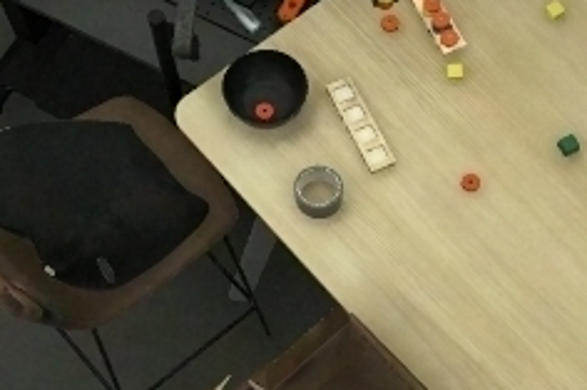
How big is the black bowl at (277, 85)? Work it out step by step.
Real size ≈ 17.3 cm
Edges: (221, 89), (308, 89)
Size in the image = 308 - 221 = 87 px
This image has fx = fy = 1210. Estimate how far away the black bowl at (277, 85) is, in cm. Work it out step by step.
Depth = focal length · real size / size in the image = 1210 · 17.3 / 87 = 240.6 cm
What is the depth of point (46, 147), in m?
2.470
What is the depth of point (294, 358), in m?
2.243
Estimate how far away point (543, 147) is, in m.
2.430
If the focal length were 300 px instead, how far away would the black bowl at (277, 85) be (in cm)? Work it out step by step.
Depth = focal length · real size / size in the image = 300 · 17.3 / 87 = 59.7 cm
